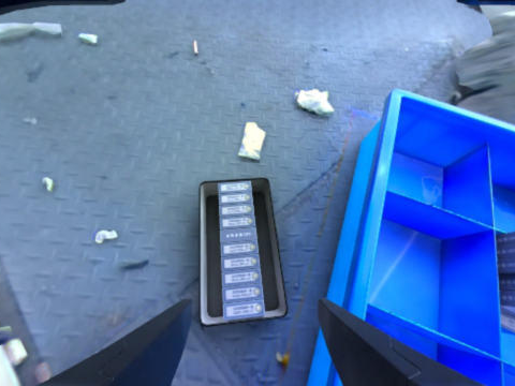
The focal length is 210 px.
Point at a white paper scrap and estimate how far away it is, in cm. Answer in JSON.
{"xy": [248, 144], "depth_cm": 36.2}
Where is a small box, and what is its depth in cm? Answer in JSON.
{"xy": [248, 293], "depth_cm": 22.9}
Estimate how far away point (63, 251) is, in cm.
28.2
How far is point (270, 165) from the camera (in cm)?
35.2
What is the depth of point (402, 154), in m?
0.37
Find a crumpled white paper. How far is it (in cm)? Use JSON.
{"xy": [312, 99], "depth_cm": 38.6}
